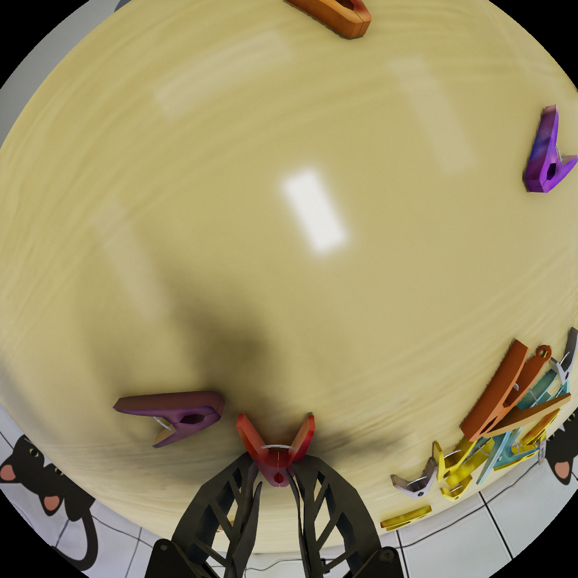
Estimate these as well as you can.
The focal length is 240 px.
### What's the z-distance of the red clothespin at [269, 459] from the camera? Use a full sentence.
The range from the camera to the red clothespin at [269, 459] is 9.2 cm.

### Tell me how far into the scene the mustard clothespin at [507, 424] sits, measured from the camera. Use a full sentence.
The camera is separated from the mustard clothespin at [507, 424] by 8.0 cm.

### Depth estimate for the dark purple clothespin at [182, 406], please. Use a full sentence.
Looking through the camera, the dark purple clothespin at [182, 406] is about 7.7 cm away.

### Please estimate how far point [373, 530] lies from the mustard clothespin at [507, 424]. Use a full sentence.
Measured point to point, point [373, 530] and the mustard clothespin at [507, 424] are 10.0 cm apart.

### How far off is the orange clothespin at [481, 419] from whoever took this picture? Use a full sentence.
The picture puts the orange clothespin at [481, 419] at a depth of 8.6 cm.

